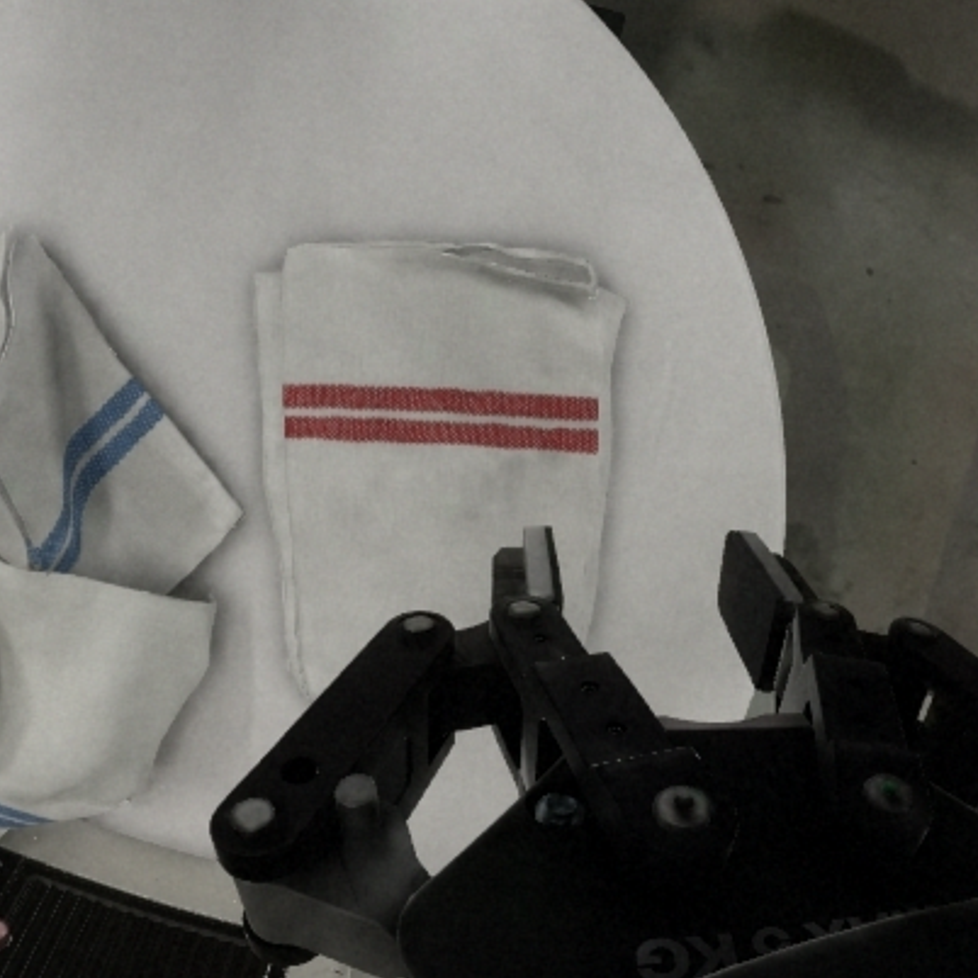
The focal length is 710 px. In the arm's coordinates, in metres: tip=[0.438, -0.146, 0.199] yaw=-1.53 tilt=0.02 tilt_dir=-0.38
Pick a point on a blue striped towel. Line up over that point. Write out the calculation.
Blue striped towel: pixel (47, 424)
Going straight down, the gripper lands at: (566, 424)
Offset right in the picture ≈ -0.226 m
Offset up in the picture ≈ 0.015 m
Picture right, in the arm's axes = (cos(yaw), sin(yaw)) = (cos(-1.53), sin(-1.53)) = (0.041, -0.999)
Picture up, in the arm's axes = (-sin(yaw), cos(yaw)) = (0.999, 0.041)
Move = offset right · picture right + offset up · picture up = -0.226 · (0.041, -0.999) + 0.015 · (0.999, 0.041) = (0.006, 0.226) m
Target = tip + move = (0.438, -0.146) + (0.006, 0.226) = (0.444, 0.080) m
Length of the move = √(0.006² + 0.226²) = 0.226 m
Lined up before the move (within 0.02 m)? 0.226 ≥ 0.02, so no
